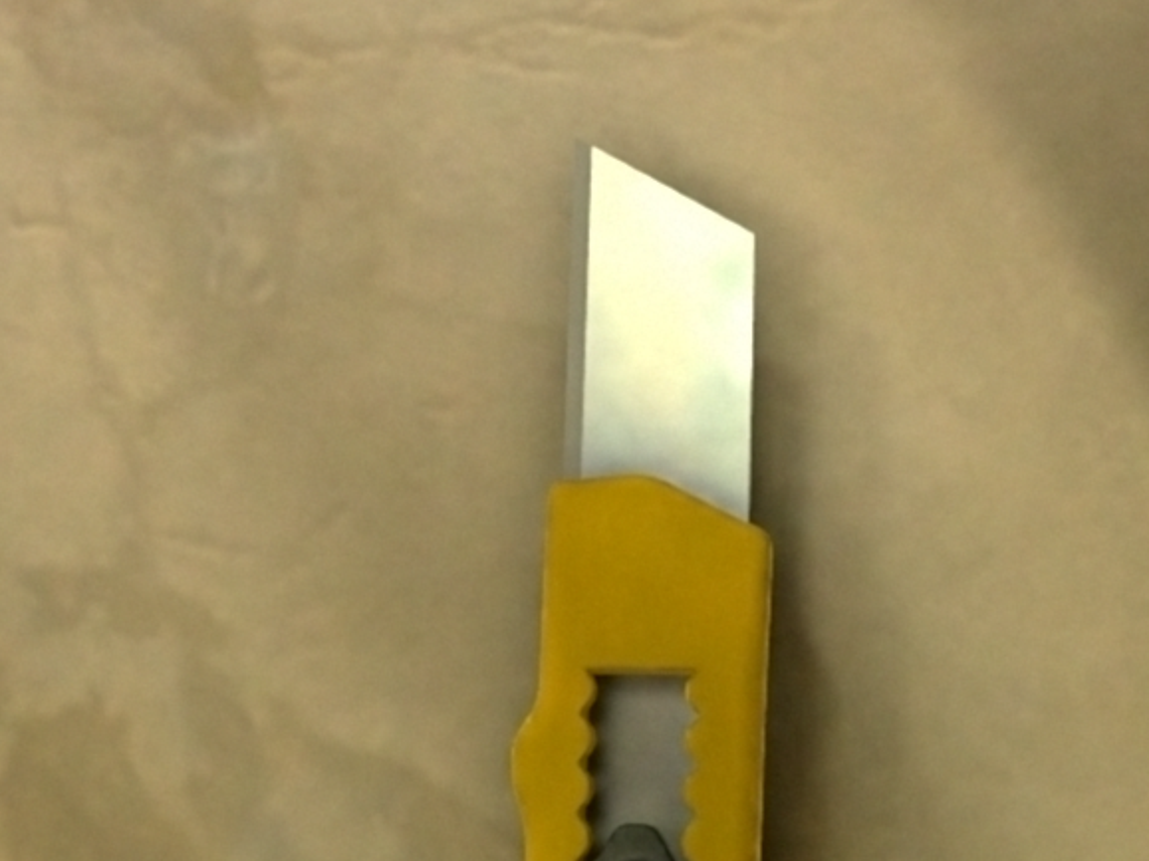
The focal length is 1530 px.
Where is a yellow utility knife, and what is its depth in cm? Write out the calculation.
Position in the image: (665, 270)
Edges: (512, 776), (761, 784)
Span in pixels = √((761 − 512)² + (784 − 776)²) = 249 px
Real span ≈ 2.2 cm
Depth = focal length × real span / span in pixels = 1530 × 2.2 / 249 = 13.5 cm
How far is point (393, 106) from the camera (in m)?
0.170
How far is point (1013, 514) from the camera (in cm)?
16.1
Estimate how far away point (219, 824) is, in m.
0.163
